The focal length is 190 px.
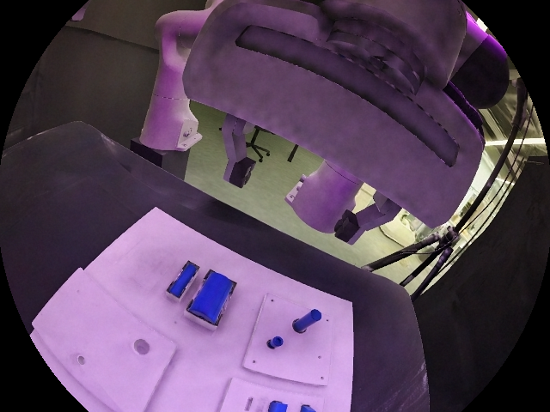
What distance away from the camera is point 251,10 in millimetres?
61

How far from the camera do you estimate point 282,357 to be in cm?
17.5

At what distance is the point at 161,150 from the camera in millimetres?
440

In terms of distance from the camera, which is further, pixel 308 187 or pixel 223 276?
pixel 308 187

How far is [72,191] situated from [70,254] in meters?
0.145

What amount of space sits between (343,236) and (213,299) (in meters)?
0.150

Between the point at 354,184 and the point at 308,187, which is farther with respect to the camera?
the point at 308,187

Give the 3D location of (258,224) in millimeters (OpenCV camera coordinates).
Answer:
(-33, 37, 379)

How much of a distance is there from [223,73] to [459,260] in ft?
5.231

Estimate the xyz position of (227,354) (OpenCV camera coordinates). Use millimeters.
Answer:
(-53, 164, 163)

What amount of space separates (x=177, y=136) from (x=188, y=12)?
0.343 metres

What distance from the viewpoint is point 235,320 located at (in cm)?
20.2

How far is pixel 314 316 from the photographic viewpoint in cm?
19.4

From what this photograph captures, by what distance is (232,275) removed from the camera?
0.833ft

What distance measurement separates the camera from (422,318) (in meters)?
0.846

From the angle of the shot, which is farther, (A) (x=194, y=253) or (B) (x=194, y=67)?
(A) (x=194, y=253)

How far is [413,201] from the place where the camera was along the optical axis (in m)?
0.093
